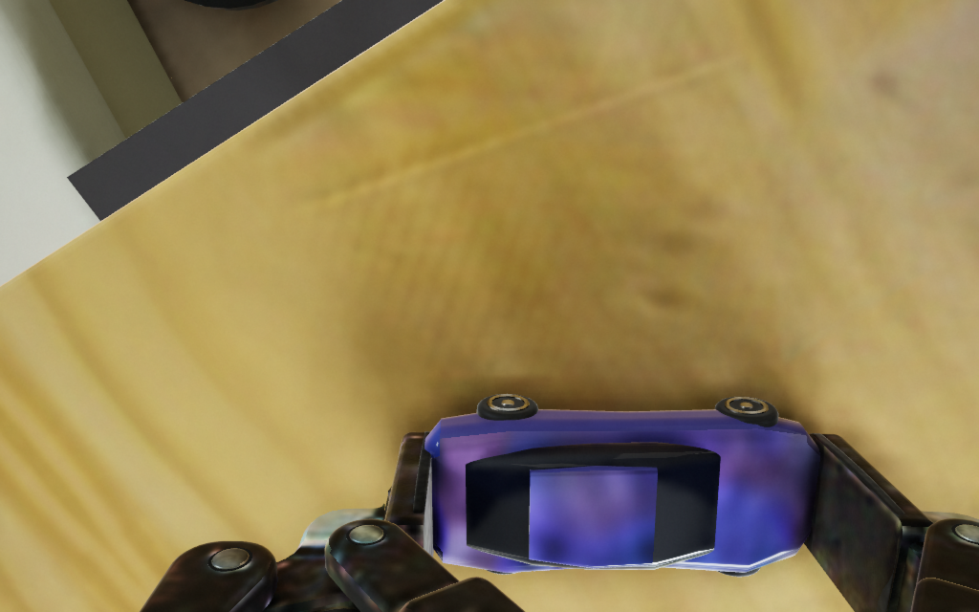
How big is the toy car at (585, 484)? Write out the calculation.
Real size ≈ 7.3 cm
Edges: (432, 483), (816, 486)
Size in pixels = √((816 − 432)² + (486 − 483)²) = 384 px
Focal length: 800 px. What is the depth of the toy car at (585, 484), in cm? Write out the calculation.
Depth = focal length × real size / size in pixels = 800 × 7.3 / 384 = 15.2 cm
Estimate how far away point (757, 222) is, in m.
0.153
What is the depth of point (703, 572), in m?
0.172
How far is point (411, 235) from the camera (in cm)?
15.3
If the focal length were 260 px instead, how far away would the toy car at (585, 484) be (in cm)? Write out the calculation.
Depth = focal length × real size / size in pixels = 260 × 7.3 / 384 = 4.9 cm
